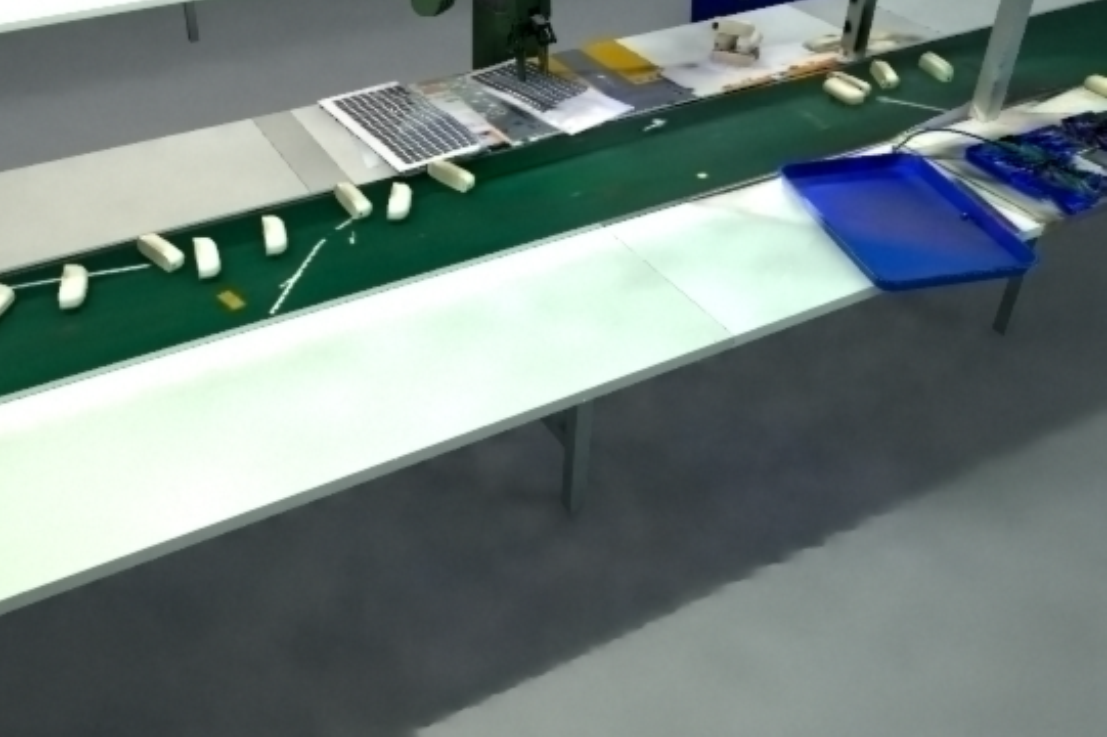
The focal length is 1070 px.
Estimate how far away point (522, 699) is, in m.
2.033
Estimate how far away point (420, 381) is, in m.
1.665
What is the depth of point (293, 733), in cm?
197.6
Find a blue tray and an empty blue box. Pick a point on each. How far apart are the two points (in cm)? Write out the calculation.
Blue tray: pixel (880, 218), depth: about 205.9 cm
Empty blue box: pixel (1050, 189), depth: about 214.8 cm
Offset across the image: about 38.2 cm
Depth offset = 214.8 - 205.9 = 8.9 cm
Distance = sqrt(offset across the image^2 + depth offset^2) = sqrt(38.2^2 + 8.9^2) = 39.2 cm
